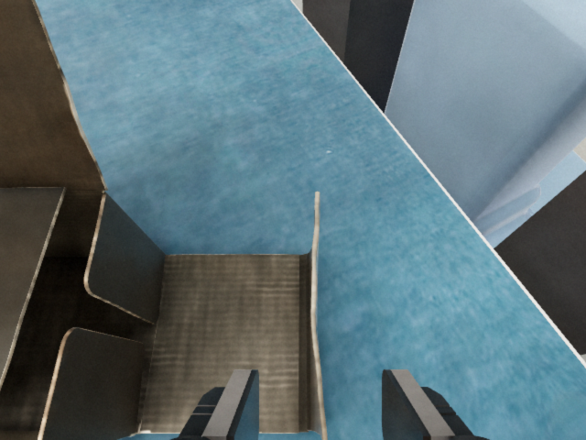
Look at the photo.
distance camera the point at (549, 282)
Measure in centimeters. 40.0 centimeters
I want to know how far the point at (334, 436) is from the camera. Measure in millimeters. 203 millimeters
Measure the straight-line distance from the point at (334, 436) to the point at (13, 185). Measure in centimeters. 19.7 centimeters
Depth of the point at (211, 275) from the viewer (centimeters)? 24.2 centimeters
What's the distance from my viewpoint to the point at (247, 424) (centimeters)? 9.4 centimeters
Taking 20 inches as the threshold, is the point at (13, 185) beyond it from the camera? no
